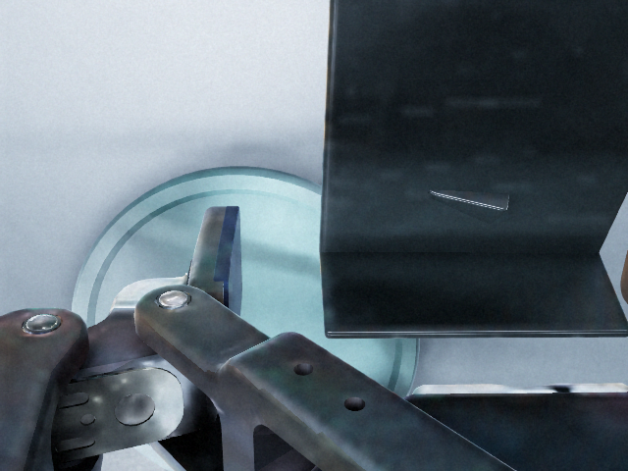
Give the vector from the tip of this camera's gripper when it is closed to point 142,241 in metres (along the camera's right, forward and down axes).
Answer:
(-0.082, 0.065, 0.006)

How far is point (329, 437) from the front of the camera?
7.9cm

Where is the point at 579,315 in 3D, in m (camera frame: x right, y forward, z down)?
(0.052, 0.142, 0.016)

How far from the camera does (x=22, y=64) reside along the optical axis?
0.744 ft

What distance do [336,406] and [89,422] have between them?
0.04m

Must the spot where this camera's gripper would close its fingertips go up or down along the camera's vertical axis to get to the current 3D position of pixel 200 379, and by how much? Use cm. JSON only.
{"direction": "down", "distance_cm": 2.3}

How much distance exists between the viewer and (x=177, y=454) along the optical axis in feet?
0.37

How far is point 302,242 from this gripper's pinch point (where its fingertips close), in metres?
0.07

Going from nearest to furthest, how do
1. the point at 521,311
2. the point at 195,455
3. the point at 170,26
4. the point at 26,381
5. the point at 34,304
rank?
1. the point at 26,381
2. the point at 195,455
3. the point at 521,311
4. the point at 170,26
5. the point at 34,304

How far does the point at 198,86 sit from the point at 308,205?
0.05 meters

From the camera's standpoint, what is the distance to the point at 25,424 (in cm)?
8.5

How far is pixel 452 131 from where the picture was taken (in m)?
0.13

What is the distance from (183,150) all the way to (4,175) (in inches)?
2.34

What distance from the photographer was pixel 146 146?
0.762 feet

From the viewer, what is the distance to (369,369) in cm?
24.2

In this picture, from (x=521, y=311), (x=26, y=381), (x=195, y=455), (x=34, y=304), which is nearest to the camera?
(x=26, y=381)

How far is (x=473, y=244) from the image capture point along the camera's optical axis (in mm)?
151

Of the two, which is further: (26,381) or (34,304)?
(34,304)

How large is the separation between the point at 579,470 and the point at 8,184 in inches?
8.11

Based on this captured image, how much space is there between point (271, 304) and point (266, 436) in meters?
0.15

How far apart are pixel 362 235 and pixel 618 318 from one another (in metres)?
0.05

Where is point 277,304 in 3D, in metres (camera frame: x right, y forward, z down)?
(-0.012, 0.238, 0.023)

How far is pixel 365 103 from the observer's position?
12.3 cm

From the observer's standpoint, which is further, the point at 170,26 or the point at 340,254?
the point at 170,26

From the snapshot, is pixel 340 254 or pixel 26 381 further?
pixel 340 254

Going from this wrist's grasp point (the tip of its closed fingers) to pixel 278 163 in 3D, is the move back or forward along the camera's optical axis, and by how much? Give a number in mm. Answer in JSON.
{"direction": "forward", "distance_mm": 63}

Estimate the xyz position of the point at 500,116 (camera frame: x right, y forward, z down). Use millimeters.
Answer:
(33, 126, -21)
